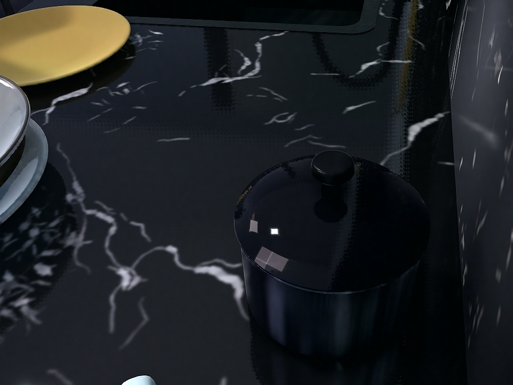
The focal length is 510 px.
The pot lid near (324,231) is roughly eleven centimetres across.
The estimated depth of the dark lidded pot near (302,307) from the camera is twenty-seven centimetres.
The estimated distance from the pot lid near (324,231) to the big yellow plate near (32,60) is fifty centimetres.
